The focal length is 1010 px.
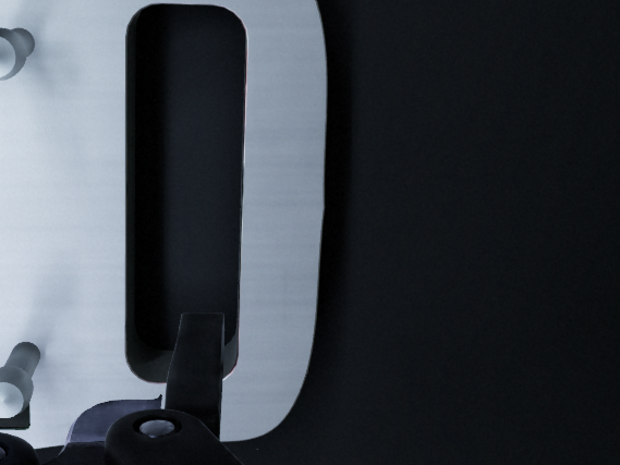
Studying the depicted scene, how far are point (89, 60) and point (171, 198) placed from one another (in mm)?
48

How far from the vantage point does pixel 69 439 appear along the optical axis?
126 millimetres

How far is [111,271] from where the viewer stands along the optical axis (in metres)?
0.25

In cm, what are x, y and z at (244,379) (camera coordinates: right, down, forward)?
(-1.7, 3.8, 26.2)

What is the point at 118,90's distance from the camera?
23.8 centimetres

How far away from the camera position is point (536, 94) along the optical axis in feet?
0.87

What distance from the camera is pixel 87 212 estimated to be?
24.6cm

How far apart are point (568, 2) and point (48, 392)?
16.7 cm

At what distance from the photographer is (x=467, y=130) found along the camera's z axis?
268 millimetres

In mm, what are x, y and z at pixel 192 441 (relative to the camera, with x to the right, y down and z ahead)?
(-13, 23, 114)

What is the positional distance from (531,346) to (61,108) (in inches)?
5.68

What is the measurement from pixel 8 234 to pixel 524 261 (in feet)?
0.45

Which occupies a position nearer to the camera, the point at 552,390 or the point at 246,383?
the point at 246,383

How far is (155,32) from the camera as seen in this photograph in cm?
25.4

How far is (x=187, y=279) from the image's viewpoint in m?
0.28

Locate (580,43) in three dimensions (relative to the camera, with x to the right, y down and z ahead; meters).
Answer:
(0.070, -0.049, 0.263)

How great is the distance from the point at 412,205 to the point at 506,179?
0.03 meters

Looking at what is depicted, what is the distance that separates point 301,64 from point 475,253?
0.08 metres

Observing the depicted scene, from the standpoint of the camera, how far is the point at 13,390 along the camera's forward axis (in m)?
0.23
